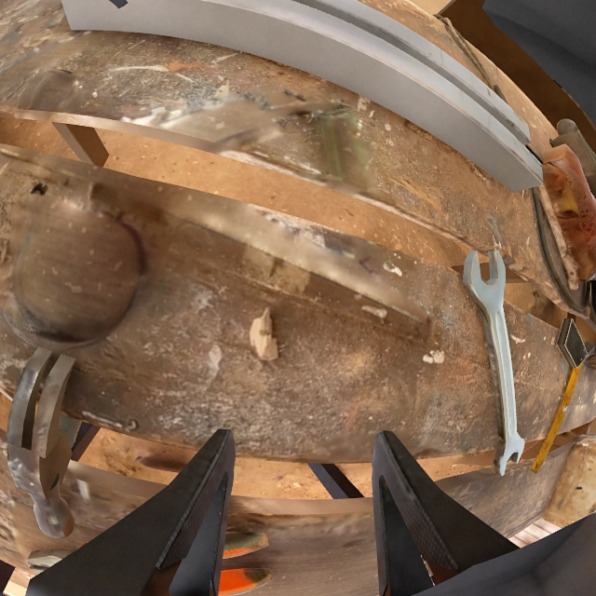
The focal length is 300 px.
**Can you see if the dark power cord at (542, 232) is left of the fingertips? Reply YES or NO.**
NO

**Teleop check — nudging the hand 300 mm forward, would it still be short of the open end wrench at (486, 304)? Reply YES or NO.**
NO

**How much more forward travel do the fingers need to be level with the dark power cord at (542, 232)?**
~202 mm

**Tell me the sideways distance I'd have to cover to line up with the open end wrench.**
148 mm to the right

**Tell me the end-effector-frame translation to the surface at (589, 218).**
346 mm to the right, 72 mm up, 191 mm forward

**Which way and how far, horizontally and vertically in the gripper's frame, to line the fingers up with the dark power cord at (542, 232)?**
270 mm to the right, 41 mm up

